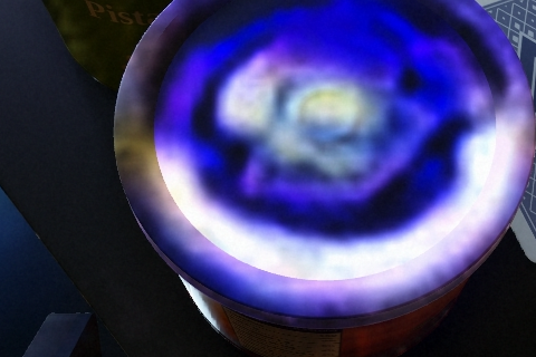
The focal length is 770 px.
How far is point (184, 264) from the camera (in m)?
0.15
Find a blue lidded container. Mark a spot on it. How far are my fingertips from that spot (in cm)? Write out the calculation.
Where the fingertips would meet: pixel (345, 322), depth ≈ 14.7 cm
Blue lidded container: pixel (287, 161), depth ≈ 15.7 cm
Ahead = object depth - fingertip depth = 15.7 - 14.7 = 1.0 cm
Right of the fingertips ≈ -1.1 cm
Down from the fingertips ≈ -3.1 cm
Distance = √(ahead² + right² + down²) = √(1.0² + (-1.1)² + (-3.1)²) = 3.4 cm
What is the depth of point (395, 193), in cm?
15.5
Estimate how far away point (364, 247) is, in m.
0.15
